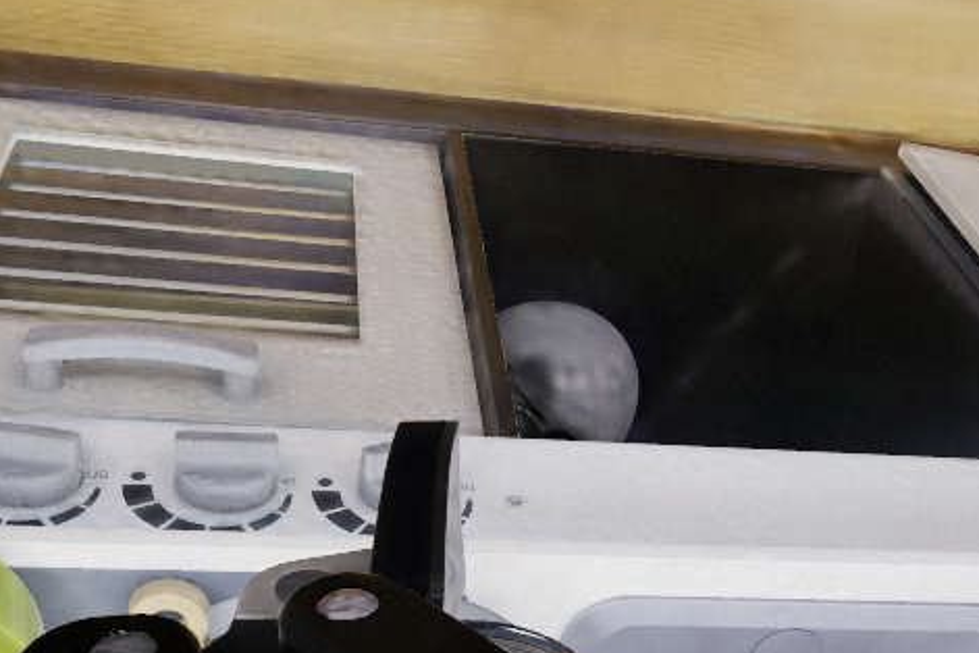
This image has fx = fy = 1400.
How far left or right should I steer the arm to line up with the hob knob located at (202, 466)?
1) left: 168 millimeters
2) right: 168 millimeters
1) left: 168 millimeters

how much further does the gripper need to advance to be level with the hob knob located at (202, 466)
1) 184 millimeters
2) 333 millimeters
2) 333 millimeters

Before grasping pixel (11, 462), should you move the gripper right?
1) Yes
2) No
2) No

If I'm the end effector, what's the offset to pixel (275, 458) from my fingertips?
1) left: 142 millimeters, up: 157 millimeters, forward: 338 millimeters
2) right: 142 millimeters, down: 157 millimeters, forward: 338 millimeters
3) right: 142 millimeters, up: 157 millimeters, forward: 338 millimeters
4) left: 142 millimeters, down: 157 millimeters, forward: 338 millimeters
4) left: 142 millimeters, down: 157 millimeters, forward: 338 millimeters

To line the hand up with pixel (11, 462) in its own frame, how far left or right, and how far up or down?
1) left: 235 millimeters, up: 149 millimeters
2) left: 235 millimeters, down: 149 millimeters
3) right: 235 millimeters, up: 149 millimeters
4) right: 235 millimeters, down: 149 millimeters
2) left: 235 millimeters, down: 149 millimeters

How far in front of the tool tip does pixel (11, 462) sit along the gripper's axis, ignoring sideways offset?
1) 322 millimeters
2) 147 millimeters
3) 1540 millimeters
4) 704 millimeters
1) 322 millimeters

